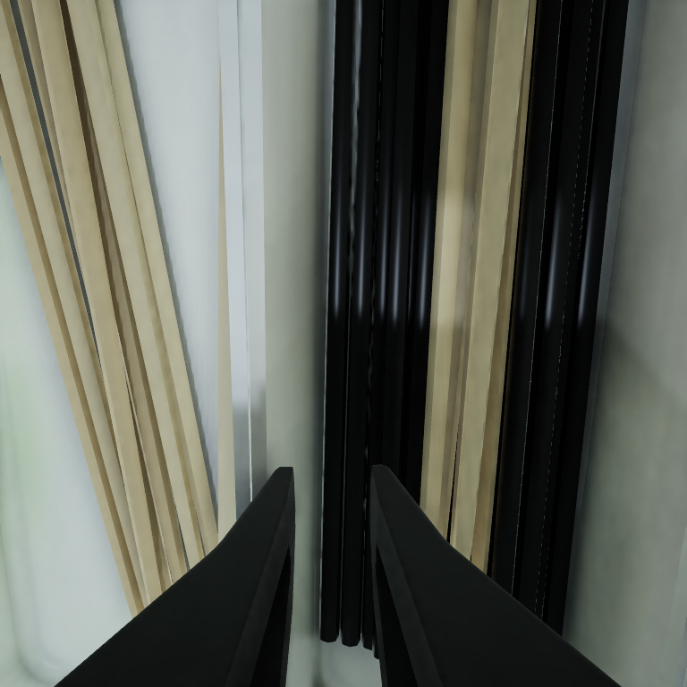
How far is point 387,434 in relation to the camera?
0.495 ft

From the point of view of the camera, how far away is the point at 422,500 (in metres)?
0.15

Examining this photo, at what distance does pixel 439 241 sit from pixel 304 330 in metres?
0.04

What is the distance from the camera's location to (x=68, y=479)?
173mm

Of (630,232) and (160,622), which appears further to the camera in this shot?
(630,232)

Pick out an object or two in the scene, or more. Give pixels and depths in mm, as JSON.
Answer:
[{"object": "black chopstick", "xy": [358, 282], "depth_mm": 147}]

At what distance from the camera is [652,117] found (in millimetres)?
125

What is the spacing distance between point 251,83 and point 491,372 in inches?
3.35

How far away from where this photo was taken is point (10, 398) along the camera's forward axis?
169mm

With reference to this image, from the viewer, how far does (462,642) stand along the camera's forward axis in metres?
0.06

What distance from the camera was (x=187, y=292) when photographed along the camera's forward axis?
0.16 metres

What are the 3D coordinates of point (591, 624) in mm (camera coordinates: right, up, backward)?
(62, -71, -149)

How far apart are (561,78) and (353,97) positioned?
0.05 metres

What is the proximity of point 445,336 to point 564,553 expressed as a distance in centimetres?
7.0

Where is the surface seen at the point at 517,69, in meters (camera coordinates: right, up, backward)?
(0.035, 0.055, -0.120)

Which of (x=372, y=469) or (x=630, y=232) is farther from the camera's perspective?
(x=630, y=232)

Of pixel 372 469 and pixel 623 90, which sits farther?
pixel 623 90

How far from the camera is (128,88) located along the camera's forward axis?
0.14 m
